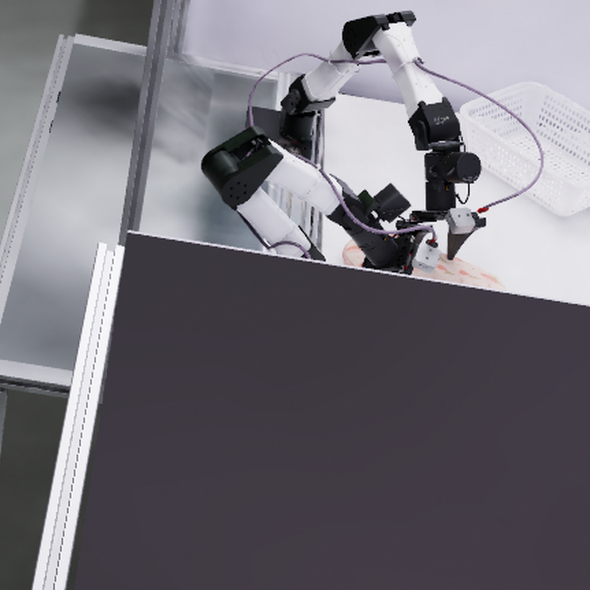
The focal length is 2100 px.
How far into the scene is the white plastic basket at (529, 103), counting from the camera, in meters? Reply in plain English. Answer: From the viewpoint of this photo, the white plastic basket at (529, 103) is 4.52 meters away.
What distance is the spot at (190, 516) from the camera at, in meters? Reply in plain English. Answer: Measured from the camera, the spot at (190, 516) is 2.56 meters away.
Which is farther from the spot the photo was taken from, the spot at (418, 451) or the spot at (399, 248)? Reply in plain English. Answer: Comparing the spot at (399, 248) and the spot at (418, 451), the more distant object is the spot at (399, 248).
